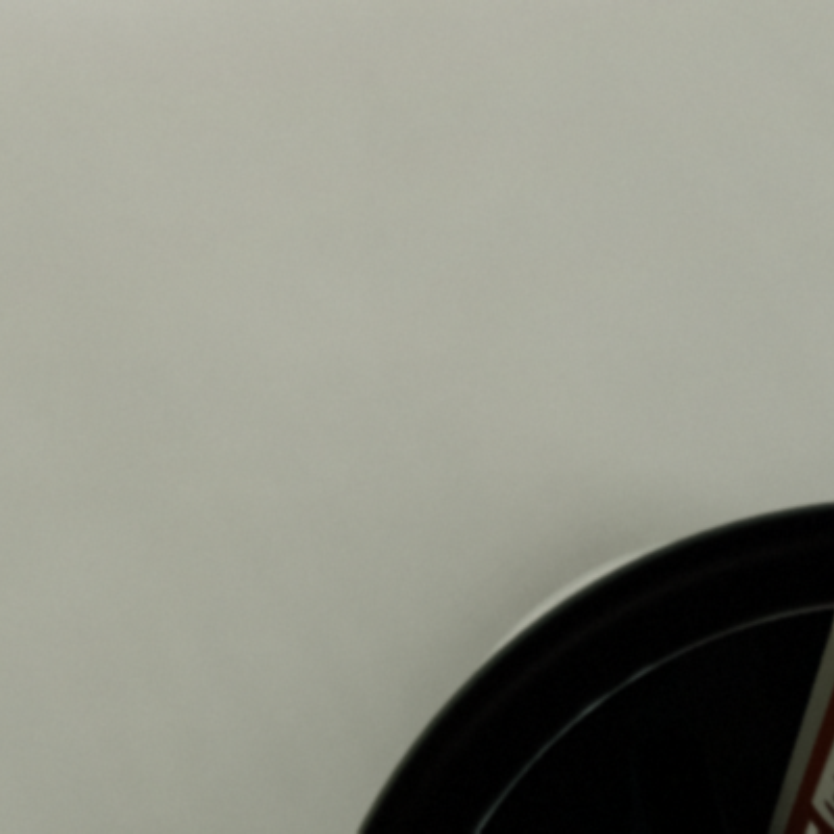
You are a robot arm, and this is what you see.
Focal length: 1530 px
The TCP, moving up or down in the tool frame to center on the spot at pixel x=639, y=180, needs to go 6.3cm up.
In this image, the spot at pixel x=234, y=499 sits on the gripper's left.
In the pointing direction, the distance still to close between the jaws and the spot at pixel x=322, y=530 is 6.2cm.
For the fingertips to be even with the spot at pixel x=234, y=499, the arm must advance 6.4cm.
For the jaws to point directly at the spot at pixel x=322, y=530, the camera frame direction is up.
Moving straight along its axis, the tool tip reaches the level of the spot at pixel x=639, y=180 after 7.5cm.
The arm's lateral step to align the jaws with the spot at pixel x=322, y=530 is 6.1cm to the left.
